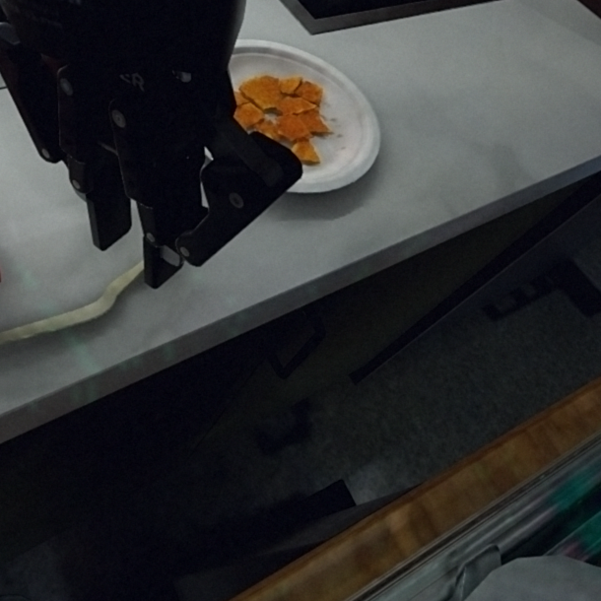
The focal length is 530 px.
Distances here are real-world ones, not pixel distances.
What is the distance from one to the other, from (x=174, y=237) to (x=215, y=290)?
90 millimetres

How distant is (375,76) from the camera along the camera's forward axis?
0.44 metres

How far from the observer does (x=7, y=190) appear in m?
0.28

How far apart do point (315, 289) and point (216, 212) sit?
6.84 inches

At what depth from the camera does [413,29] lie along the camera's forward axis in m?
0.49

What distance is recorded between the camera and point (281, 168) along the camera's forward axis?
0.543ft

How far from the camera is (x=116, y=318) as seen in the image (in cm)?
26.7

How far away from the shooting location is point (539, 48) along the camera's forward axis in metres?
0.54

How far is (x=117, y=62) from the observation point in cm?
12.7

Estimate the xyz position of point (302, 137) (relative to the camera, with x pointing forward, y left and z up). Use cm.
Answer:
(36.5, -0.1, 11.5)

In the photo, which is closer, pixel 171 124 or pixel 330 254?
pixel 171 124

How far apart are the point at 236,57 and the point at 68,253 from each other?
0.20 m

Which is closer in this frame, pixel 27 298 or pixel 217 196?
pixel 217 196

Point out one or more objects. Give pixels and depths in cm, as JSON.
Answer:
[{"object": "plate", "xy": [335, 155], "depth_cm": 37.0}, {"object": "cream fork", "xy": [107, 298], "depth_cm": 26.4}]

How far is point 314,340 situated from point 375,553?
19.1cm

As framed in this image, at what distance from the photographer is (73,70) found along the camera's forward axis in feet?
0.53

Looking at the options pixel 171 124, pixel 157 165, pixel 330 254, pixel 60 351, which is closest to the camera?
pixel 171 124

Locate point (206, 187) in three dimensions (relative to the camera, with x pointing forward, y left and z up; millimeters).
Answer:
(164, 30, 36)
